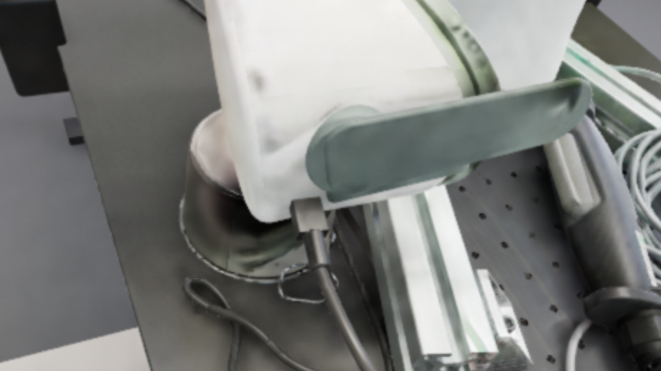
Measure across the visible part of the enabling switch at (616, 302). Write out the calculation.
True size ≈ 4.3 cm
Opposite edges: (585, 316), (656, 286)
Size in pixels = √((656 - 585)² + (316 - 286)²) = 77 px
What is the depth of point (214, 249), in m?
0.271
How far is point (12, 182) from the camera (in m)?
1.097
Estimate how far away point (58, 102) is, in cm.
126.0
